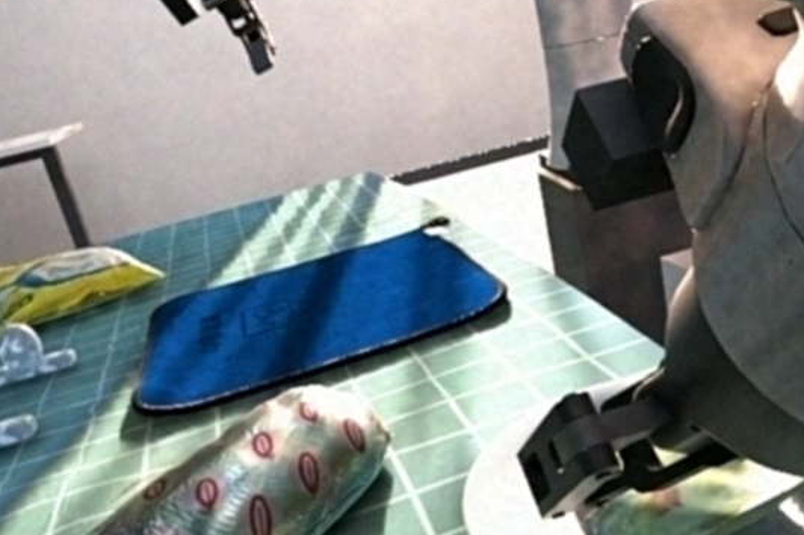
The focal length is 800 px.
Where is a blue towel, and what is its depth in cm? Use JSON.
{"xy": [380, 292], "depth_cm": 69.8}
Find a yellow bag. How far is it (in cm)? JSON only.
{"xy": [85, 275], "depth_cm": 85.0}
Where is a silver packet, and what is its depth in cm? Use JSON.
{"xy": [210, 496], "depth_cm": 36.3}
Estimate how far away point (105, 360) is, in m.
0.71
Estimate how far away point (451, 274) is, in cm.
70.2
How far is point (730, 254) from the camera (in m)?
0.17
